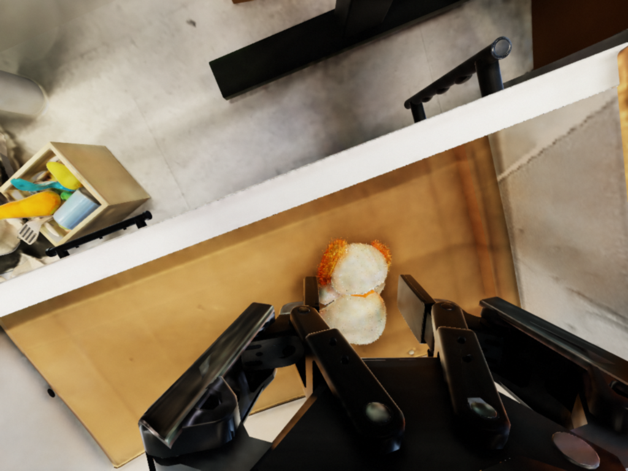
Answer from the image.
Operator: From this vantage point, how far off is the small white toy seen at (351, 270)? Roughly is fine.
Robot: Roughly 15cm from the viewpoint.
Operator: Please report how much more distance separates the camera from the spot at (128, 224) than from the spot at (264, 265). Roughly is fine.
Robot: The gap is 31cm.
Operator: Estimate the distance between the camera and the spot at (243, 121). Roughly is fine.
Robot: The camera is 60cm from the spot at (243, 121).
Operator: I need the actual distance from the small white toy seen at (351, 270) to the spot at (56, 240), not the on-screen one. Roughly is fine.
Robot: Looks like 64cm.
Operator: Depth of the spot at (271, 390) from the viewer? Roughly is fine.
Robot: Looks like 21cm.
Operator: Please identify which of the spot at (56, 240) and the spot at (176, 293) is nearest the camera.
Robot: The spot at (176, 293) is nearer the lens.
